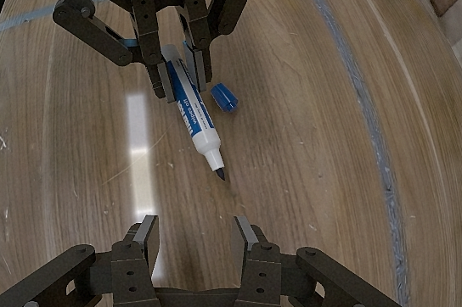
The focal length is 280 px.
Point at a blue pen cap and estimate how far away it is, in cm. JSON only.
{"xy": [226, 97], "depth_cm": 24.7}
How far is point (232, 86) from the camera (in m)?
0.269
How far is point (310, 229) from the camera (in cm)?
24.8
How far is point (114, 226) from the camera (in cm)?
24.5
